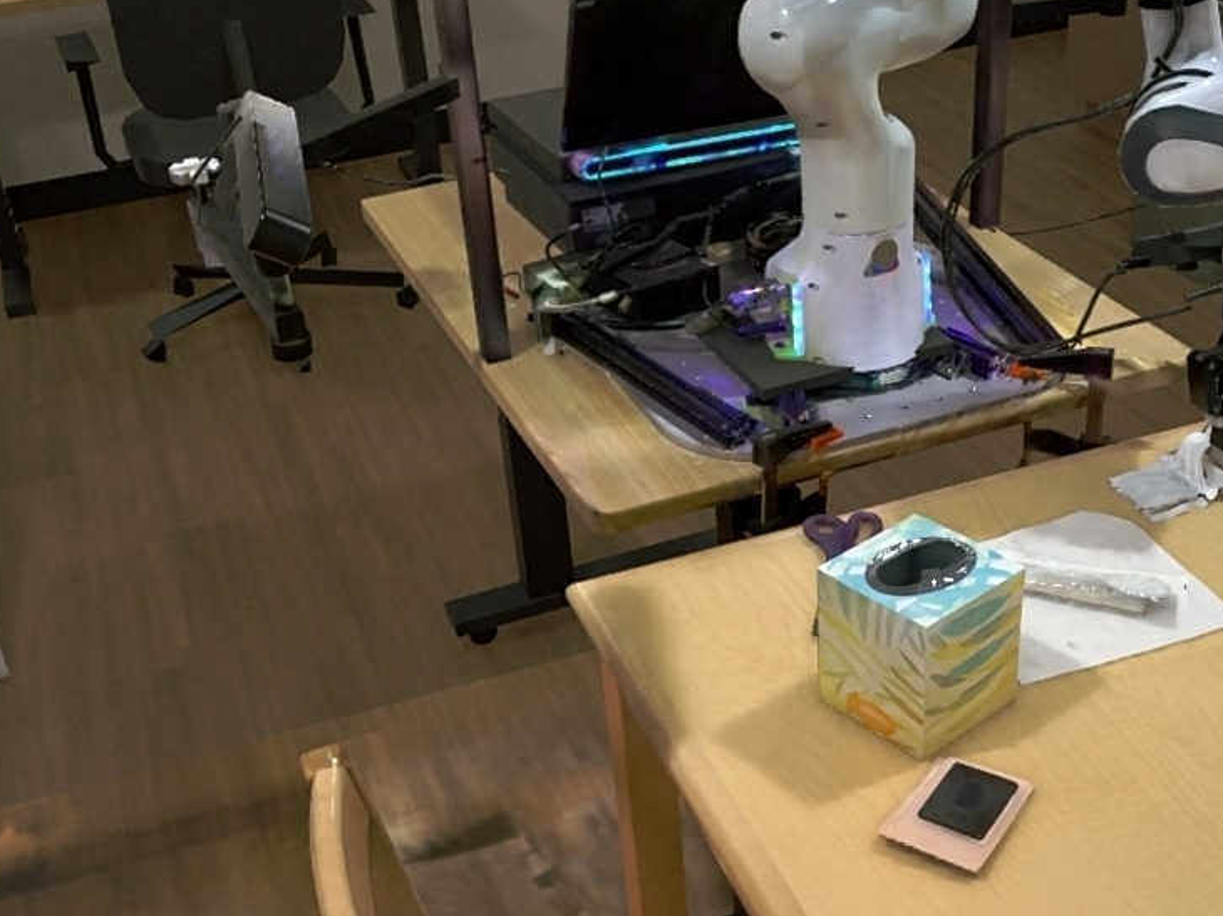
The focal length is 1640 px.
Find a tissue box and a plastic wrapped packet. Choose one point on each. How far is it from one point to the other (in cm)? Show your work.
Tissue box: pixel (902, 607), depth: about 120.3 cm
Plastic wrapped packet: pixel (1111, 586), depth: about 139.2 cm
Difference in the image plane: about 20.8 cm
Depth difference = 139.2 - 120.3 = 18.9 cm
Distance = sqrt(difference in the image plane^2 + depth difference^2) = sqrt(20.8^2 + 18.9^2) = 28.1 cm
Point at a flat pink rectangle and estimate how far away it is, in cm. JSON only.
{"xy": [962, 814], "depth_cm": 118.4}
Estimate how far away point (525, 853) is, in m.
2.331
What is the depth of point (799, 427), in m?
1.596
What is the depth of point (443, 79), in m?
1.647
